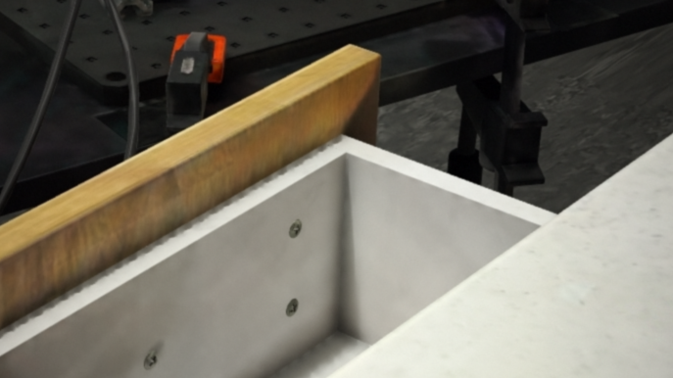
Which one is more distant from the lens: the spot at (x=36, y=75) or the spot at (x=269, y=261)? Reply in plain English. It's the spot at (x=36, y=75).
How far off is the spot at (x=582, y=225) from whoever took this picture? I need it in centimetres. Reply in plain English. 71.8 cm or so.
Find the distance between the spot at (x=95, y=5) and the camera. I need it in centimetres. Reply in plain English. 116.3 cm or so.
I'd like to know the distance between the spot at (x=171, y=18) and the spot at (x=56, y=345). I need it in centimetres. Reply in plain English. roughly 40.7 cm
Compute the depth of the spot at (x=56, y=345) in camera coordinates. I need it in centimetres. Reply in plain English. I'd estimate 77.6 cm.
The spot at (x=36, y=75) and the spot at (x=269, y=261): distance? I need it in centimetres. Reply in plain English. About 27.6 cm apart.
